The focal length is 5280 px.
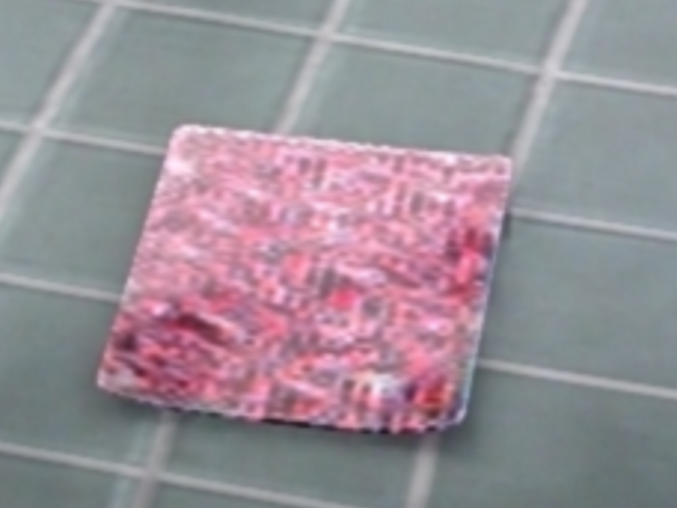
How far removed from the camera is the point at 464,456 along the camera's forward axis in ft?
2.648

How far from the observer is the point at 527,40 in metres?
0.921

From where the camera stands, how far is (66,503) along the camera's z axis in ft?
2.591

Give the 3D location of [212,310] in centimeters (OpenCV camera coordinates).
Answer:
(-2.0, 0.9, 83.4)

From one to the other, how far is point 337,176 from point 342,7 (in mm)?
62

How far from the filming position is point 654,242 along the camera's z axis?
2.839ft

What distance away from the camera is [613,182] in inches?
34.69

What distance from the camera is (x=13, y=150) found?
879mm

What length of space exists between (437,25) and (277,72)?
3.4cm

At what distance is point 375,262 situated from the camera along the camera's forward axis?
0.850 metres

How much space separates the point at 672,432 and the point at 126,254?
0.097 m

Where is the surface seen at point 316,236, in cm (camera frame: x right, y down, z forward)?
(-0.4, -0.3, 85.6)

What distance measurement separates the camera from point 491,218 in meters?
0.864

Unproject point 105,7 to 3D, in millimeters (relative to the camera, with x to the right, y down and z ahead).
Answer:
(-41, -43, 923)

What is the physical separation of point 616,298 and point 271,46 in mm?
96

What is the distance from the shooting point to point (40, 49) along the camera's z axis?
909mm
